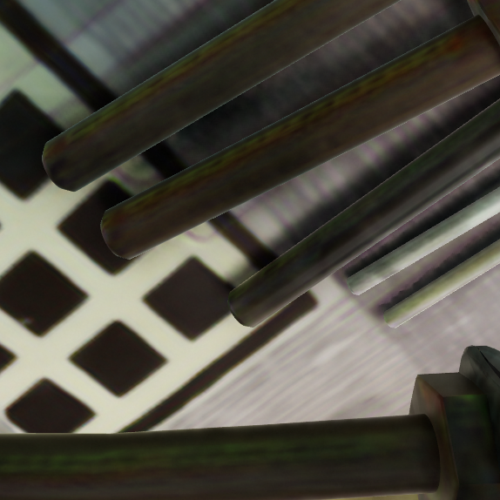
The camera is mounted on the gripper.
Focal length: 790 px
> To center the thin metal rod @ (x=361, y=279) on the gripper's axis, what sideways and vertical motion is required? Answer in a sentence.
In the gripper's own frame, pointing the fingers straight at the thin metal rod @ (x=361, y=279) calls for a shift of 4.1 cm right and 1.1 cm down.
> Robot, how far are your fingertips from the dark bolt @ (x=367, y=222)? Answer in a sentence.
Measured from the fingertips, the dark bolt @ (x=367, y=222) is 5.2 cm away.
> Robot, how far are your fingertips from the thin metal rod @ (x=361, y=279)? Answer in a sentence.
Measured from the fingertips, the thin metal rod @ (x=361, y=279) is 5.7 cm away.
